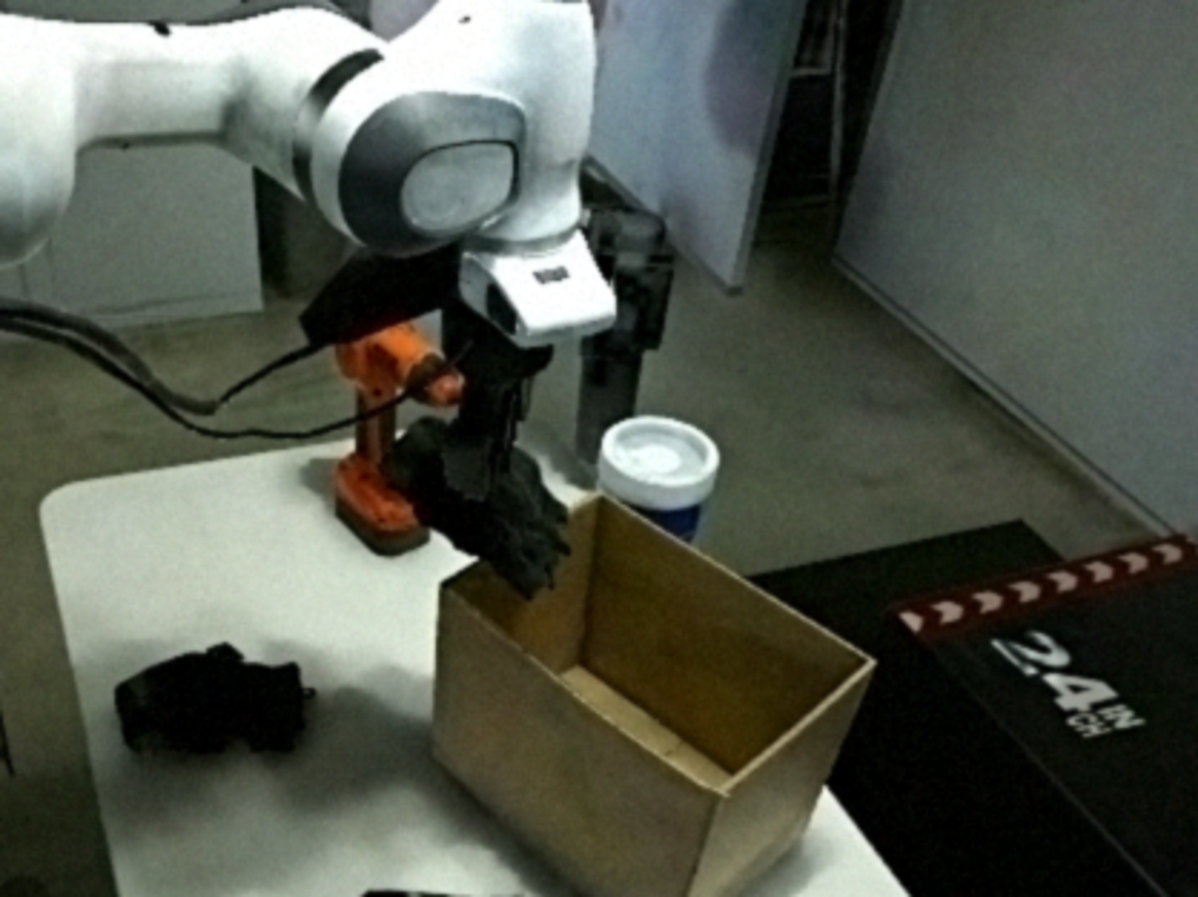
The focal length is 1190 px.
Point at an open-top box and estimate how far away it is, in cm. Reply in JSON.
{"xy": [726, 821], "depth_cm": 83.0}
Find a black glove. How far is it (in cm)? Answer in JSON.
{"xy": [417, 477], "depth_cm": 85.8}
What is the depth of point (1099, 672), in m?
1.797
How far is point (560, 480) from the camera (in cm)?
140.9
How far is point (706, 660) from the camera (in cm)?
102.3
